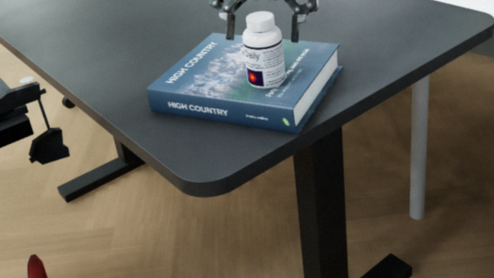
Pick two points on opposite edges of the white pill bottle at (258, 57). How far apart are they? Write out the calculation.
Real span: about 5.4 cm
Edge pixels: (245, 59), (283, 55)
Apparent span = sqrt((283 - 245)^2 + (59 - 55)^2) = 38 px
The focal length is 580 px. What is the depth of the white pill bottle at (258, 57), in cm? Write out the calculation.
Depth = focal length * real span / apparent span = 580 * 5.4 / 38 = 82.4 cm
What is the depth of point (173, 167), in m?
0.749
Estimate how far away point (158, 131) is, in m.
0.832
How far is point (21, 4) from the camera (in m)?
1.427
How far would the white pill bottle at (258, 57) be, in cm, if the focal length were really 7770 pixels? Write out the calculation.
Depth = focal length * real span / apparent span = 7770 * 5.4 / 38 = 1104.2 cm
